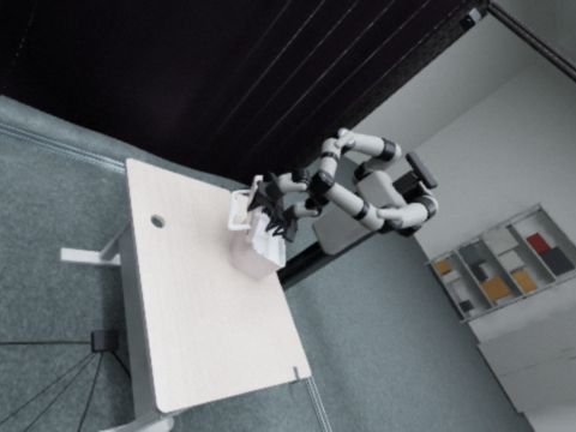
Measured from the camera, the farther of the point at column 129, row 136 and the point at column 58, row 222 is the point at column 129, row 136.
Measured from the camera, the farther of the point at column 414, row 191 and the point at column 165, row 252 is the point at column 414, row 191.
Measured from the camera, the farther of the point at column 342, row 149 and the point at column 342, row 99 is the point at column 342, row 99.
In this image, the depth of the point at column 184, row 305 is roughly 0.95 m.
Between the point at column 414, row 191 and the point at column 184, row 305, the distance is 1.05 m.
Measured point to point, the point at column 58, row 222 and the point at column 342, row 149 are 1.29 m apart.
